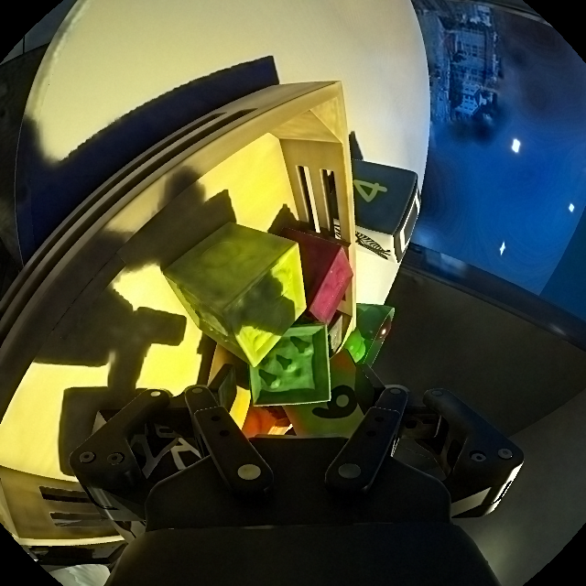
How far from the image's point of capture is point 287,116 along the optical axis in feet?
0.30

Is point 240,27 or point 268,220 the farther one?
point 268,220

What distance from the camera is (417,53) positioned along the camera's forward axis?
319mm

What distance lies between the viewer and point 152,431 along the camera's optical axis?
0.10 m

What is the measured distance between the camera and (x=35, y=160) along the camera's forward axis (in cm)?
5.3

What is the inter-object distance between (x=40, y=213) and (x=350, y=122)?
0.28m

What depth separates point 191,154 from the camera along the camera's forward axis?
67mm

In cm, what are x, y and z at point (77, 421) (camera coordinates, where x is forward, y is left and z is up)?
(10.0, 12.8, -7.6)

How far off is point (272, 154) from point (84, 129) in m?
0.12

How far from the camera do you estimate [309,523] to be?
0.137ft

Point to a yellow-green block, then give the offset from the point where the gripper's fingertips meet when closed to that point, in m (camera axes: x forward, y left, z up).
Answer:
(231, 305), offset (-0.050, 0.027, 0.045)

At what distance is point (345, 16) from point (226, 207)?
9.27 inches

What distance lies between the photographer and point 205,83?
98mm

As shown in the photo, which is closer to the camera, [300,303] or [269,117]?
[269,117]

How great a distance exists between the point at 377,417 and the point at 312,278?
0.386 ft

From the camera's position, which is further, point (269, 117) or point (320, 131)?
point (320, 131)

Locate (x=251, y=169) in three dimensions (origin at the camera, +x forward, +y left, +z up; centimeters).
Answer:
(15.1, 2.7, 7.9)

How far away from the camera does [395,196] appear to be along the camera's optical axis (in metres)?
0.22
